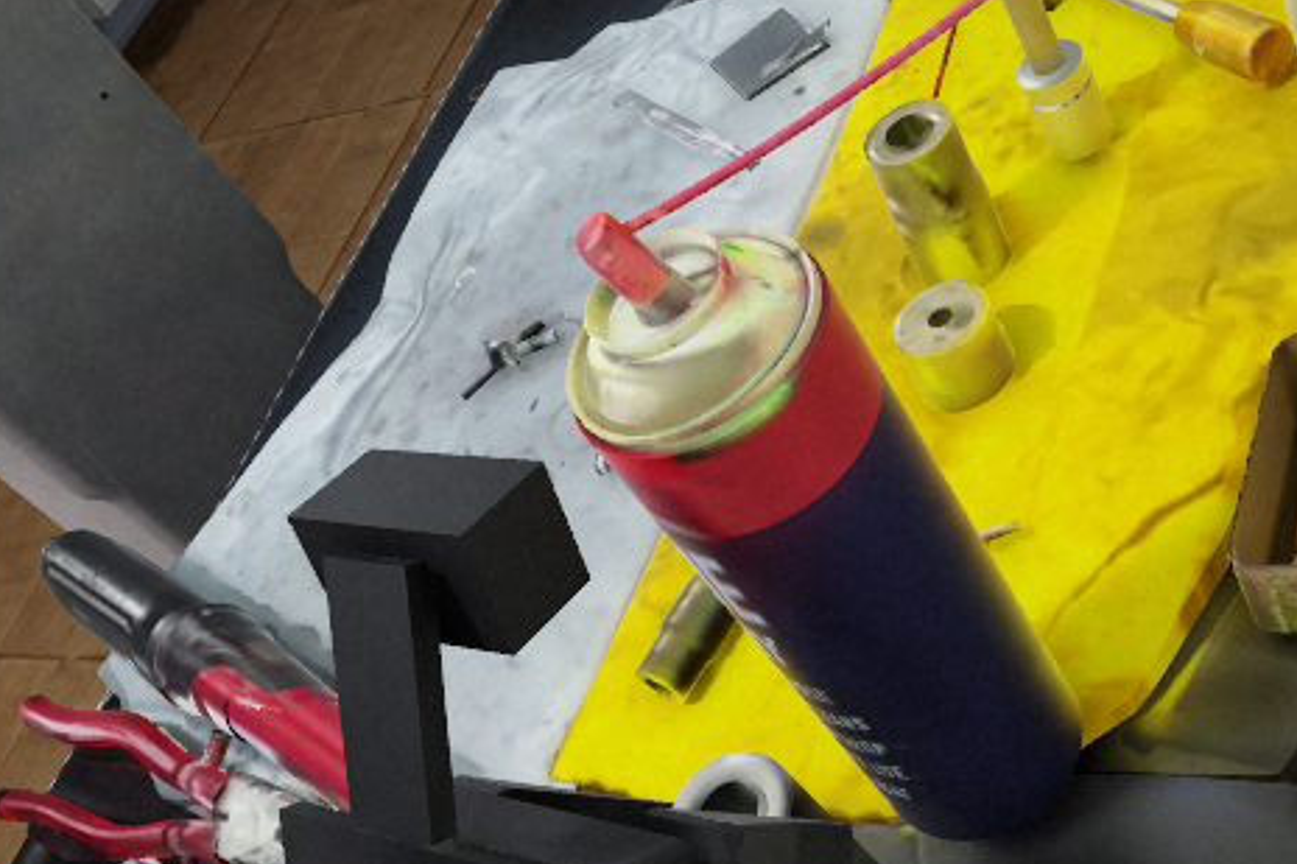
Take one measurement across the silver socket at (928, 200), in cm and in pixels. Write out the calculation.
Actual size ≈ 3.2 cm
Edges: (891, 217), (983, 177)
Apparent size = √((983 - 891)² + (217 - 177)²) = 100 px
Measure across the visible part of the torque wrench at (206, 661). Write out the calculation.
Actual size ≈ 4.0 cm
Edges: (178, 706), (240, 609)
Apparent size = √((240 - 178)² + (706 - 609)²) = 115 px
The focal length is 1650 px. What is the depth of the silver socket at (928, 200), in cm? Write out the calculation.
Distance from the camera = focal length × actual size / apparent size = 1650 × 3.2 / 100 = 52.8 cm
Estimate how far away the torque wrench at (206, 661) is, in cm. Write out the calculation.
Distance from the camera = focal length × actual size / apparent size = 1650 × 4.0 / 115 = 57.4 cm
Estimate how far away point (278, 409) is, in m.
0.712
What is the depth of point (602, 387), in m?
0.320
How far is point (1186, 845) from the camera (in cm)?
41.3
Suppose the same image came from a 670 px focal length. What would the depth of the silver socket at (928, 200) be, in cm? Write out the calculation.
Distance from the camera = focal length × actual size / apparent size = 670 × 3.2 / 100 = 21.4 cm
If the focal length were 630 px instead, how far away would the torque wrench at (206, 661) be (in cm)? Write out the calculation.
Distance from the camera = focal length × actual size / apparent size = 630 × 4.0 / 115 = 21.9 cm
